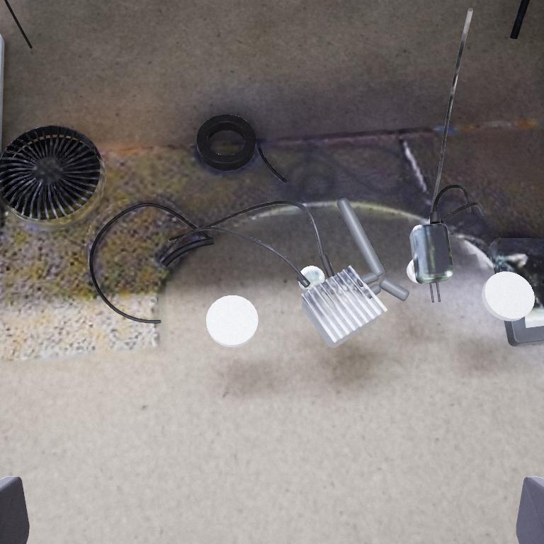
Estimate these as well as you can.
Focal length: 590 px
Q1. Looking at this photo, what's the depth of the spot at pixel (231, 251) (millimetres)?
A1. 1208 millimetres

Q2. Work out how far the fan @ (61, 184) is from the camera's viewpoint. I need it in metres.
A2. 1.157 metres

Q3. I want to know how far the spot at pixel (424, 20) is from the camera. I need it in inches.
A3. 57.6 inches

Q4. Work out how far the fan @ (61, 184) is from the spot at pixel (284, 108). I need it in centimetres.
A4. 51.9 centimetres

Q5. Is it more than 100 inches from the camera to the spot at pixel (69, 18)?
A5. No

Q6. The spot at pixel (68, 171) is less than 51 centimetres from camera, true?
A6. No

